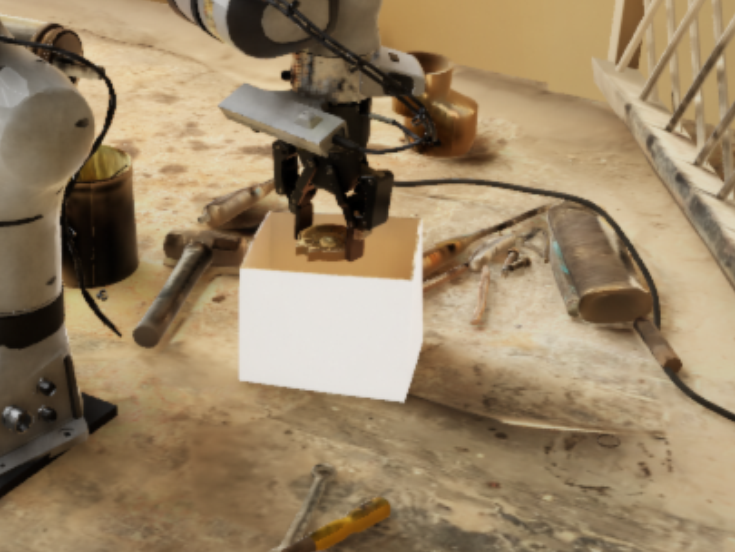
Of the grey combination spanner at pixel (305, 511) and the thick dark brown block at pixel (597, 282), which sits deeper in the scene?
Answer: thick dark brown block
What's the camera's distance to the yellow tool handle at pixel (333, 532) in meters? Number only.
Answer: 1.52
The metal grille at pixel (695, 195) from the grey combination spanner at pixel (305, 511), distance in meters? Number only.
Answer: 0.66
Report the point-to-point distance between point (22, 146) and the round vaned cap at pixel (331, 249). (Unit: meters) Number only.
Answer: 0.40
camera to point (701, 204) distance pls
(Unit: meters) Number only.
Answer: 1.94
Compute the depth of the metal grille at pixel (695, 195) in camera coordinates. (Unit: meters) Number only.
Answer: 1.96
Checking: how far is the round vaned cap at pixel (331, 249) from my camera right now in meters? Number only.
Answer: 1.73
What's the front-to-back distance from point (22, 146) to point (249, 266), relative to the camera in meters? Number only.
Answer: 0.31
